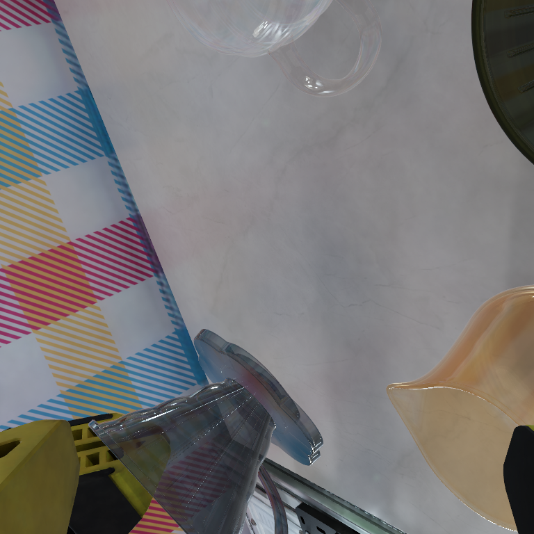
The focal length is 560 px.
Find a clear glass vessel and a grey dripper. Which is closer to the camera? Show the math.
Clear glass vessel: pixel (264, 24), depth ≈ 23.6 cm
Grey dripper: pixel (243, 408), depth ≈ 28.9 cm
Compare the depths: 23.6 < 28.9
Closer to the camera: clear glass vessel
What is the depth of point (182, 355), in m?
0.810
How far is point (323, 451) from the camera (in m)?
0.563
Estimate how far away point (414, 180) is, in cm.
32.7
